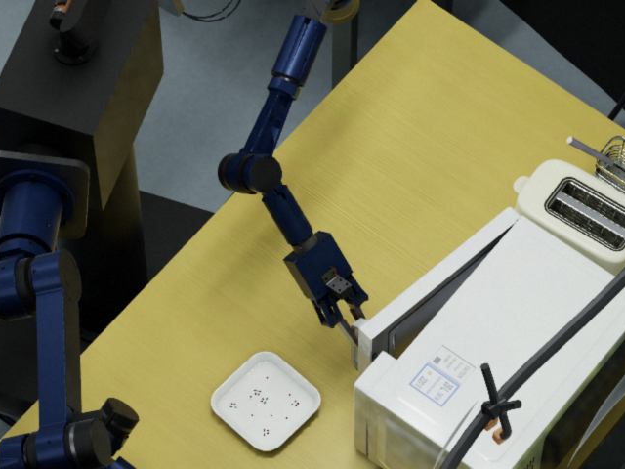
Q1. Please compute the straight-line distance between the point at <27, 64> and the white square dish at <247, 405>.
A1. 0.72 m

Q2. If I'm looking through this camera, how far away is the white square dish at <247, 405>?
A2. 4.61 m

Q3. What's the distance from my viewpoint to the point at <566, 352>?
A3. 4.38 m

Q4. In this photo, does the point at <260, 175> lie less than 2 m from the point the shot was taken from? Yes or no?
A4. no

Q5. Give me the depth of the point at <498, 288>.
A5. 4.43 m

